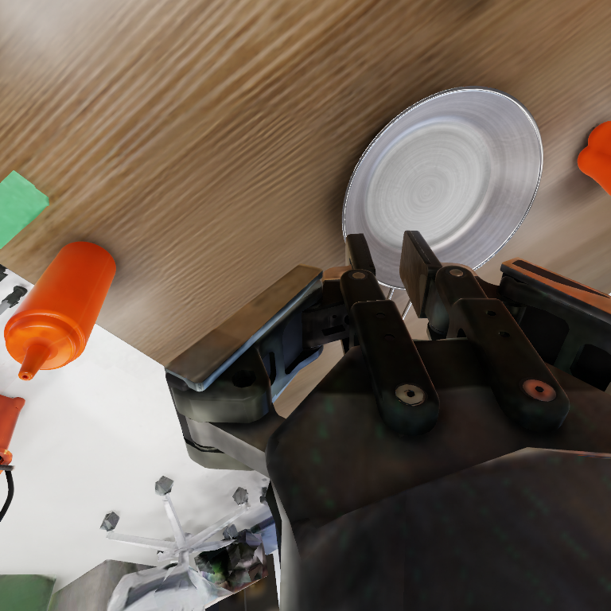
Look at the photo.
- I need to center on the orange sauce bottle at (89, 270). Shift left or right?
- Left.
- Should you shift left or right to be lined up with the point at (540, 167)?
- Right.
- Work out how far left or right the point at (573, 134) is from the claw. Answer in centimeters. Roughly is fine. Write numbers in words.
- Right by fifteen centimetres.
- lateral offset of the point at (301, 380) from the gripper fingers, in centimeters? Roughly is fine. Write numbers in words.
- Left by four centimetres.
